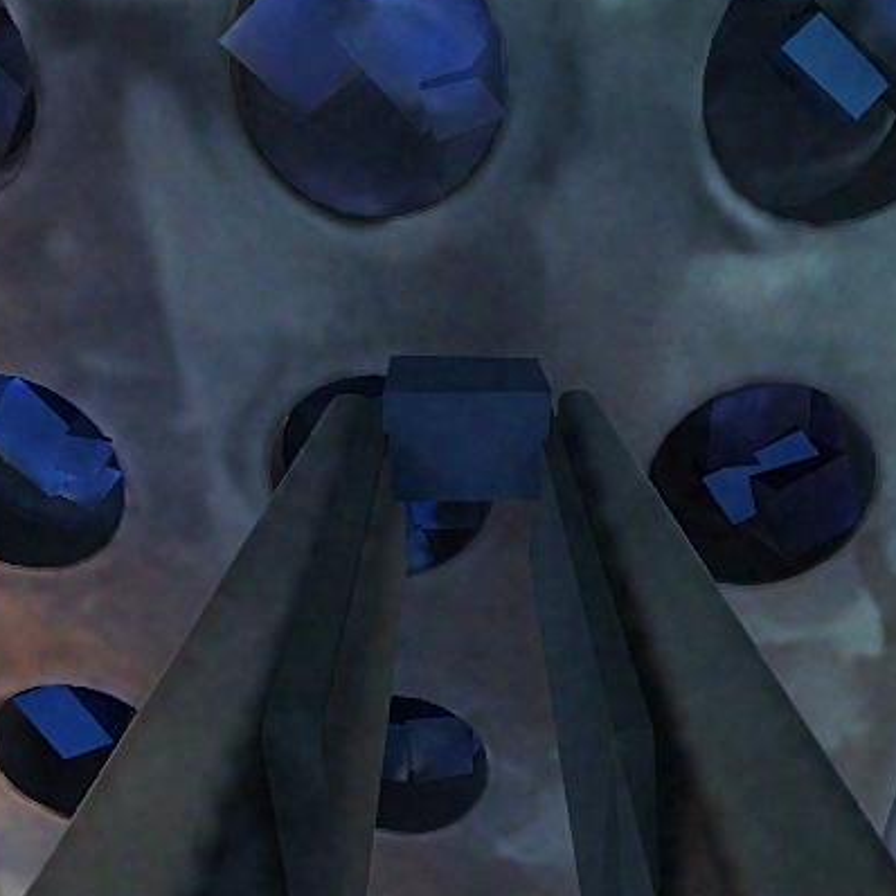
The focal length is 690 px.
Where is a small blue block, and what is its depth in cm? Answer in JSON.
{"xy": [500, 408], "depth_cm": 6.4}
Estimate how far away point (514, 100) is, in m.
0.084
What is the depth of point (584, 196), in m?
0.087
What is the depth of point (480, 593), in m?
0.110
